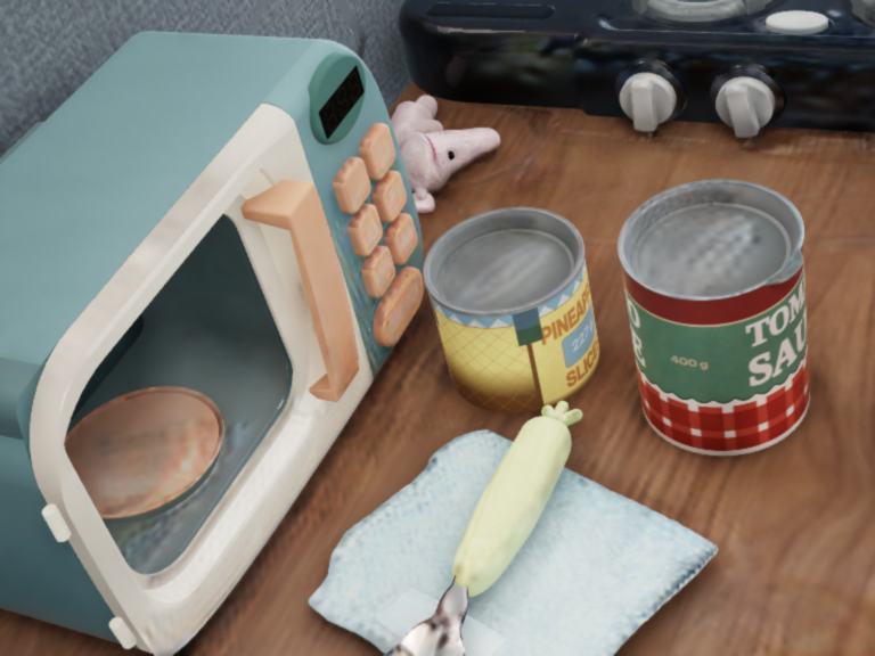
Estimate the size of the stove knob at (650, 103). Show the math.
Actual size ≈ 2.9 cm
Opposite edges: (633, 75), (662, 122)
Size in the image = √((662 − 633)² + (122 − 75)²) = 55 px
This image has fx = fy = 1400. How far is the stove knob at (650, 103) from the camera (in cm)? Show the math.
Distance = focal length × actual size / size in the image = 1400 × 2.9 / 55 = 73.8 cm
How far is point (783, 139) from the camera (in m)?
0.681
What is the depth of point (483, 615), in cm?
49.2
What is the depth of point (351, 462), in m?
0.575
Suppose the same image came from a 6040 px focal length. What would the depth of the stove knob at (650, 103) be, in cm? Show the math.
Distance = focal length × actual size / size in the image = 6040 × 2.9 / 55 = 318.5 cm
